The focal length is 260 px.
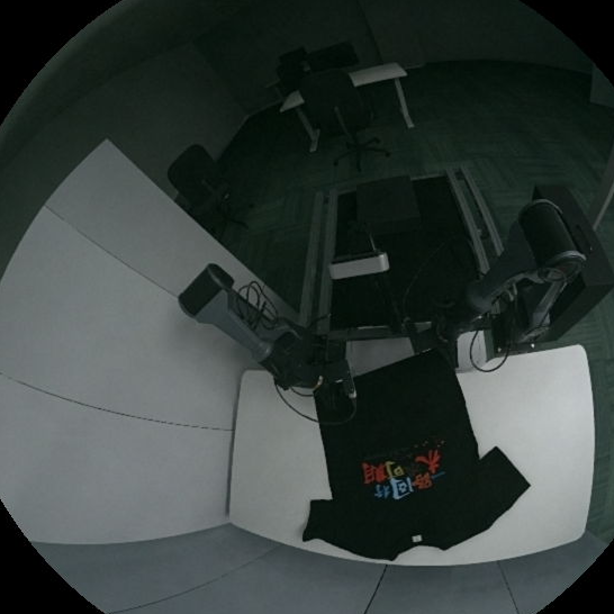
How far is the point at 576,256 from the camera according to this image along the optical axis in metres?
0.17

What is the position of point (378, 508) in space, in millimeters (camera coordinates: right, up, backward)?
(189, -556, -528)

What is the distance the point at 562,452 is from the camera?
349 mm

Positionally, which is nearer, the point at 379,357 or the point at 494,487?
the point at 494,487

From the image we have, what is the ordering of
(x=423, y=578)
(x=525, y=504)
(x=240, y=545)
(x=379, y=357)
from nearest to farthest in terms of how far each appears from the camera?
1. (x=525, y=504)
2. (x=423, y=578)
3. (x=240, y=545)
4. (x=379, y=357)

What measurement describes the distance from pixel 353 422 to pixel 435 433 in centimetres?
23.8

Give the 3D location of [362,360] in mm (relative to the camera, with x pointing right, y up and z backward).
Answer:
(260, -250, -1157)

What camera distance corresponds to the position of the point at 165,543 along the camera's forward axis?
1.652 feet

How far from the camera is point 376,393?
2.254ft

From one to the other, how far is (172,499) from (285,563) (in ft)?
1.40

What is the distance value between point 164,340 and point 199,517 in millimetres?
657

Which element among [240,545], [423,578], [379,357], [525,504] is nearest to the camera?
[525,504]

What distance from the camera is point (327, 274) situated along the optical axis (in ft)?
2.96

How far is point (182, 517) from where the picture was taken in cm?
58.3

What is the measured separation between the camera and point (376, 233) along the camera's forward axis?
900 mm

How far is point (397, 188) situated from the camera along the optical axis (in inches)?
34.77

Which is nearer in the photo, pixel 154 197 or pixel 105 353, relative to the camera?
pixel 105 353

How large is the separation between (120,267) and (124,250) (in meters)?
0.06

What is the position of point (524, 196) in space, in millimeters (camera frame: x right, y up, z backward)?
(1762, 929, -1407)

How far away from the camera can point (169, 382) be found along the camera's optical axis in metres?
0.69

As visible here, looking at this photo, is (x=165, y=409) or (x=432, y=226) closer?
(x=165, y=409)

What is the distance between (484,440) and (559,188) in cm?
116.5

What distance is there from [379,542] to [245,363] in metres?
0.84
